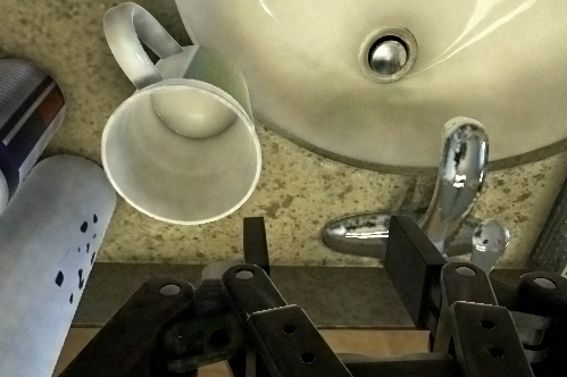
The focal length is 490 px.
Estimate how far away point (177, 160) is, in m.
0.360
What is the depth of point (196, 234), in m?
0.455
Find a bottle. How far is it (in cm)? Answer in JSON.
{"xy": [6, 118], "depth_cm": 29.8}
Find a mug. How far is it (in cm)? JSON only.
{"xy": [182, 167], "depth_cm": 35.6}
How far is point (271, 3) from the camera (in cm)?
47.1
